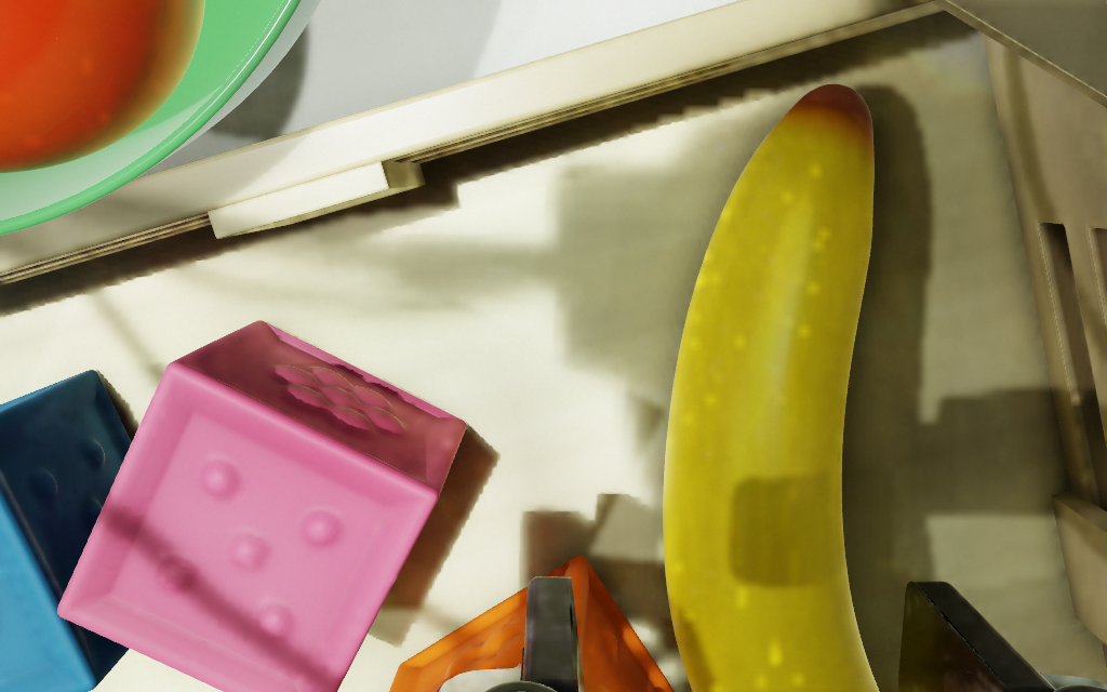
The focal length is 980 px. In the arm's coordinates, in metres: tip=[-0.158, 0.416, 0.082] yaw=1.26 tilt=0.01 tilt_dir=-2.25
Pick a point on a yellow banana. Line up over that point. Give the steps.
Yellow banana: at (743, 436)
Spot straight below the gripper: (697, 534)
Offset right in the picture: about 0.007 m
Offset up in the picture: about 0.023 m
Picture right, in the arm's axes = (cos(yaw), sin(yaw)) = (cos(1.26), sin(1.26)) = (0.306, 0.952)
Picture up, in the arm's axes = (-sin(yaw), cos(yaw)) = (-0.952, 0.306)
Move = offset right * picture right + offset up * picture up = 0.007 * (0.306, 0.952) + 0.023 * (-0.952, 0.306) = (-0.020, 0.014) m
Goal = tip + move = (-0.158, 0.416) + (-0.020, 0.014) = (-0.178, 0.430) m
Distance to move = sqrt((-0.020)^2 + 0.014^2) = 0.024 m
Lined up already (within 0.02 m)? 0.024 >= 0.02, so no
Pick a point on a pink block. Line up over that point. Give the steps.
Pink block: at (210, 495)
Spot straight below the gripper: (697, 534)
Offset right in the picture: about -0.095 m
Offset up in the picture: about 0.014 m
Picture right, in the arm's axes = (cos(yaw), sin(yaw)) = (cos(1.26), sin(1.26)) = (0.306, 0.952)
Picture up, in the arm's axes = (-sin(yaw), cos(yaw)) = (-0.952, 0.306)
Move = offset right * picture right + offset up * picture up = -0.095 * (0.306, 0.952) + 0.014 * (-0.952, 0.306) = (-0.042, -0.086) m
Goal = tip + move = (-0.158, 0.416) + (-0.042, -0.086) = (-0.200, 0.330) m
Distance to move = sqrt((-0.042)^2 + (-0.086)^2) = 0.096 m
Lined up already (within 0.02 m)? 0.096 >= 0.02, so no
